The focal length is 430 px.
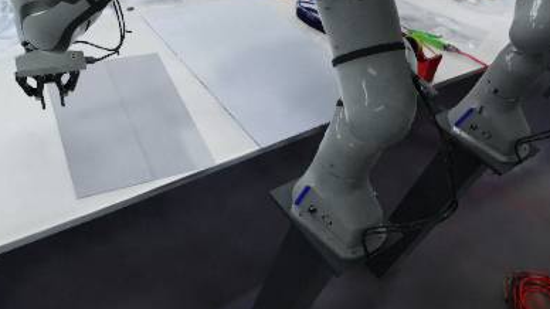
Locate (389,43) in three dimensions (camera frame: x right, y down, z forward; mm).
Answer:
(168, -168, 674)

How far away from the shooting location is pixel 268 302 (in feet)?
4.217

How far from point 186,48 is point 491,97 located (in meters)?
0.861

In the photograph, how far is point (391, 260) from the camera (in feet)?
5.616

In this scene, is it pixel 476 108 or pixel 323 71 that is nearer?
pixel 476 108

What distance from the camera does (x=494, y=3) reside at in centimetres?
200.0

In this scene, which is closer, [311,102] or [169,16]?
[311,102]

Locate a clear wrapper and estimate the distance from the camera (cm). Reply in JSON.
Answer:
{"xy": [471, 36], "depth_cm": 175.9}

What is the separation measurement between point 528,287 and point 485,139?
101.0cm

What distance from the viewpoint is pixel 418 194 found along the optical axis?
4.958 ft

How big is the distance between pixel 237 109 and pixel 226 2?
0.599 meters

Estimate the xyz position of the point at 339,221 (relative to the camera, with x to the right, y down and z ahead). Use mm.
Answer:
(127, 137, 908)

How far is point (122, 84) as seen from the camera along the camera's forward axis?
3.731 ft

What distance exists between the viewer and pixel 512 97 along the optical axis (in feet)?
3.963

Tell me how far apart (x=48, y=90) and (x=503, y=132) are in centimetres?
121.0

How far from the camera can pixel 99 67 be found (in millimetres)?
1159

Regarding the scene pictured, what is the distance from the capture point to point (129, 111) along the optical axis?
1.073 meters

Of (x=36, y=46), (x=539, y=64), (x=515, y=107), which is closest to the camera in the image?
(x=36, y=46)
